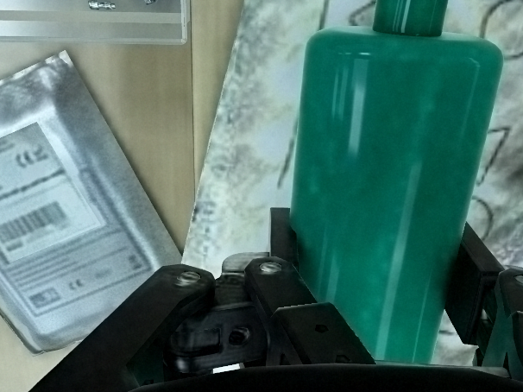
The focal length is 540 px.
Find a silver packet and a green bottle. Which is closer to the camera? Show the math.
Silver packet: at (47, 252), depth ≈ 36.9 cm
Green bottle: at (354, 155), depth ≈ 12.6 cm
Compare the depths: 12.6 < 36.9
Closer to the camera: green bottle
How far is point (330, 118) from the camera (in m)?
0.13
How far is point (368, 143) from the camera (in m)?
0.12
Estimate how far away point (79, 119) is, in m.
0.33
